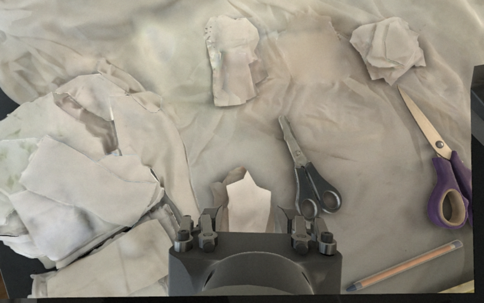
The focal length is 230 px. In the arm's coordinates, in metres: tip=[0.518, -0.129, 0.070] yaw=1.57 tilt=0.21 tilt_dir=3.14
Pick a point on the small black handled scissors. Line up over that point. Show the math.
Small black handled scissors: pixel (290, 138)
Spot straight below the gripper: (249, 207)
Error right in the picture ≈ 0.051 m
Error up in the picture ≈ 0.081 m
Picture right, in the arm's axes = (cos(yaw), sin(yaw)) = (cos(1.57), sin(1.57)) = (0.001, 1.000)
Picture up, in the arm's axes = (-sin(yaw), cos(yaw)) = (-1.000, 0.001)
Move = error right * picture right + error up * picture up = 0.051 * (0.001, 1.000) + 0.081 * (-1.000, 0.001) = (-0.081, 0.051) m
New position = tip + move = (0.518, -0.129) + (-0.081, 0.051) = (0.437, -0.078) m
Distance to move = sqrt((-0.081)^2 + 0.051^2) = 0.096 m
Lined up before moving (within 0.02 m)? 0.096 >= 0.02, so no
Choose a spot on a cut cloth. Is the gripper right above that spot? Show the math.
Cut cloth: pixel (226, 87)
Spot straight below the gripper: (249, 207)
Error right in the picture ≈ -0.029 m
Error up in the picture ≈ 0.145 m
Picture right, in the arm's axes = (cos(yaw), sin(yaw)) = (cos(1.57), sin(1.57)) = (0.001, 1.000)
Picture up, in the arm's axes = (-sin(yaw), cos(yaw)) = (-1.000, 0.001)
Move = error right * picture right + error up * picture up = -0.029 * (0.001, 1.000) + 0.145 * (-1.000, 0.001) = (-0.145, -0.029) m
New position = tip + move = (0.518, -0.129) + (-0.145, -0.029) = (0.373, -0.158) m
Distance to move = sqrt((-0.145)^2 + (-0.029)^2) = 0.148 m
Lined up (within 0.02 m)? 0.148 >= 0.02, so no
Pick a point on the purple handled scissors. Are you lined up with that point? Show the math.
Purple handled scissors: pixel (451, 174)
Spot straight below the gripper: (249, 207)
Error right in the picture ≈ 0.233 m
Error up in the picture ≈ 0.038 m
Picture right, in the arm's axes = (cos(yaw), sin(yaw)) = (cos(1.57), sin(1.57)) = (0.001, 1.000)
Picture up, in the arm's axes = (-sin(yaw), cos(yaw)) = (-1.000, 0.001)
Move = error right * picture right + error up * picture up = 0.233 * (0.001, 1.000) + 0.038 * (-1.000, 0.001) = (-0.038, 0.233) m
New position = tip + move = (0.518, -0.129) + (-0.038, 0.233) = (0.480, 0.104) m
Distance to move = sqrt((-0.038)^2 + 0.233^2) = 0.236 m
Lined up (within 0.02 m)? 0.236 >= 0.02, so no
